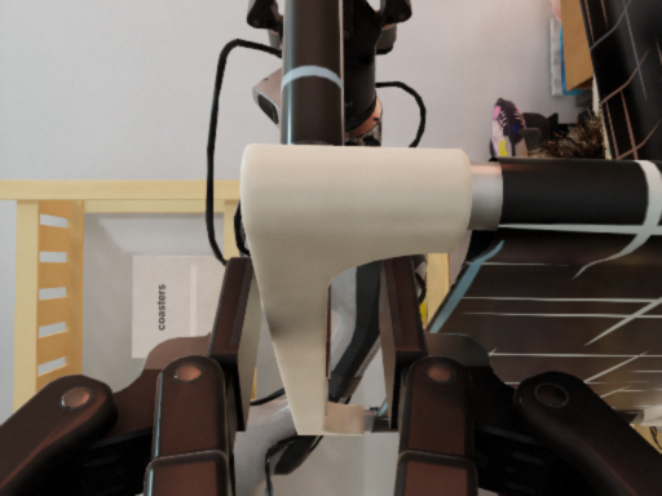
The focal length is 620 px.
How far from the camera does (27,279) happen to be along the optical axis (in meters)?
1.43

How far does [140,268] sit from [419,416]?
1477 millimetres

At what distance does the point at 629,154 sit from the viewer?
1.188 feet

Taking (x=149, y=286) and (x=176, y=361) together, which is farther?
(x=149, y=286)

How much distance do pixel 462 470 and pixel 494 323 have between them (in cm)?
7.0

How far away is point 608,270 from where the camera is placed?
4.71 inches

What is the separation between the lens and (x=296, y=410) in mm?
243

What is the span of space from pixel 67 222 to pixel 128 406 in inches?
68.38

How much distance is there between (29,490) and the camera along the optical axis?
0.316 feet

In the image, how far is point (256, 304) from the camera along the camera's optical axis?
0.496 ft

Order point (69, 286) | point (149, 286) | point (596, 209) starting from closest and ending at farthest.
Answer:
point (596, 209)
point (149, 286)
point (69, 286)

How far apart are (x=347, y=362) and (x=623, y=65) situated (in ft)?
1.05

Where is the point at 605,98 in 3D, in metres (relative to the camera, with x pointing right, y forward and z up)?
(0.170, 0.385, 0.092)

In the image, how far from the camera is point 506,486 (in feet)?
0.37

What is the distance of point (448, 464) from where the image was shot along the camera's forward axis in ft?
0.30

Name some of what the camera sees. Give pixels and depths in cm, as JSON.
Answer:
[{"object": "feather duster", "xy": [596, 137], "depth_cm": 113.9}]

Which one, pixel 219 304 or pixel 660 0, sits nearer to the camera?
pixel 219 304

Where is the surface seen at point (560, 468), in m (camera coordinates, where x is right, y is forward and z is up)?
(0.040, 0.109, -0.038)
